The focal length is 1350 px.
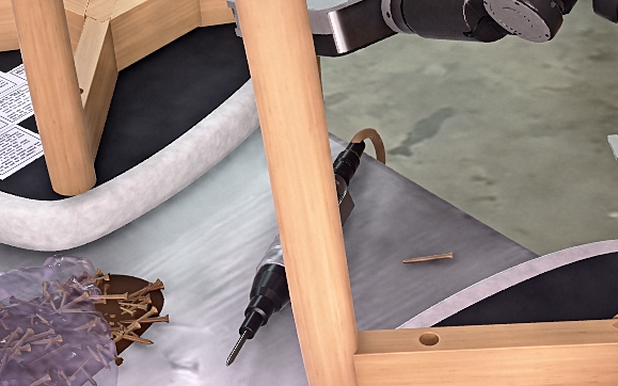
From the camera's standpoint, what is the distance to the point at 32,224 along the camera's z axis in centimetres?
114.9

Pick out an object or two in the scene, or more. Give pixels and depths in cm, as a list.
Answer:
- brown hose [369,132]: 129.9 cm

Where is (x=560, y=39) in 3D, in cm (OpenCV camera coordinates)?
(54.5, -33.2, 293.4)

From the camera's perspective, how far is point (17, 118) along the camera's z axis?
4.164 feet

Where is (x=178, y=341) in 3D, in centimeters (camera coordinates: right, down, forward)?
(-10.5, 12.0, 108.8)

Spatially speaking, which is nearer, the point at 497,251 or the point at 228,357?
the point at 228,357

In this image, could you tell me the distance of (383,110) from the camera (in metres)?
2.737

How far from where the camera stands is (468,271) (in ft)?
3.756

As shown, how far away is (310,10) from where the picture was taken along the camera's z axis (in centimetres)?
110.1

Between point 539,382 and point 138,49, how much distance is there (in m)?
0.592

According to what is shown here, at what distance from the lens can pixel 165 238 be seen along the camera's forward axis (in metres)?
1.200

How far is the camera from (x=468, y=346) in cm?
90.9

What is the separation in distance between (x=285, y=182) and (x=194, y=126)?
44.1 cm

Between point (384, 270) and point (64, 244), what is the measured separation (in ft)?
0.907

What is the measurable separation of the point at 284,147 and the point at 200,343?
0.326m

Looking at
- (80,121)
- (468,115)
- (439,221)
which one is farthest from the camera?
(468,115)

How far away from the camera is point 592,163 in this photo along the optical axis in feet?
8.379

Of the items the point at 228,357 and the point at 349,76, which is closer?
the point at 228,357
